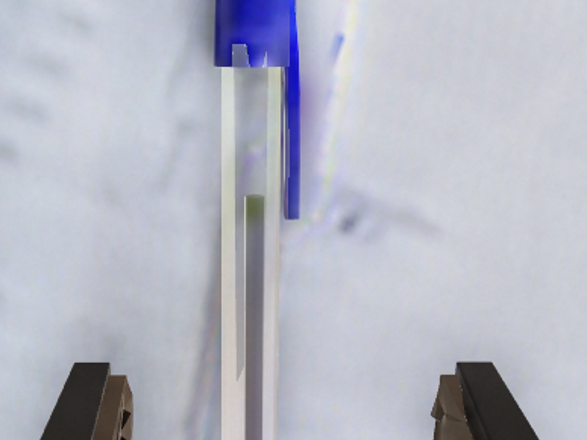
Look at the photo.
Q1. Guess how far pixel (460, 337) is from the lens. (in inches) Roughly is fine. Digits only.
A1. 6

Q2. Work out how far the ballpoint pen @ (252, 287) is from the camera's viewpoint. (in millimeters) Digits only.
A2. 142

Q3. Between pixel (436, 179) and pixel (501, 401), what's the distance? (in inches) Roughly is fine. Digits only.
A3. 2

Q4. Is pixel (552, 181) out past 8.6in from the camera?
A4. no

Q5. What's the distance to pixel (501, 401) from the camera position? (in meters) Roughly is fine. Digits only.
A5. 0.11

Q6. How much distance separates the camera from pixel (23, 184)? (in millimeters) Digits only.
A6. 144

